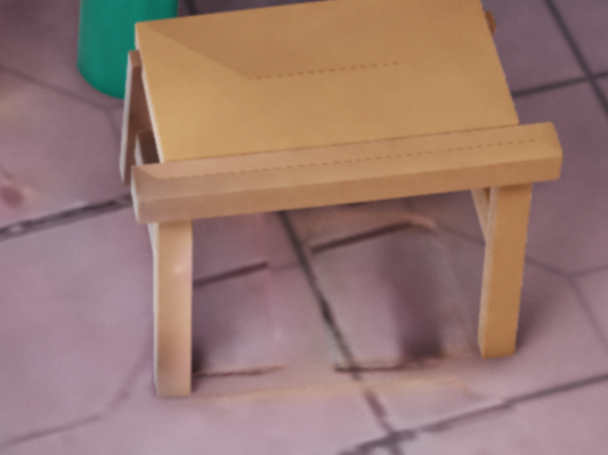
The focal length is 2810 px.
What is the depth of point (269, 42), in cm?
215.2
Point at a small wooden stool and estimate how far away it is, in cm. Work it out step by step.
Pixel: (301, 84)
Edges: (135, 212), (563, 159)
Apparent size = sqrt((563 - 135)^2 + (212 - 159)^2) = 431 px
Real size ≈ 32.1 cm
Distance from the camera = focal length * real size / apparent size = 2810 * 32.1 / 431 = 209.3 cm
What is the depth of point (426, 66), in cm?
214.3
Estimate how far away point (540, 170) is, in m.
2.097
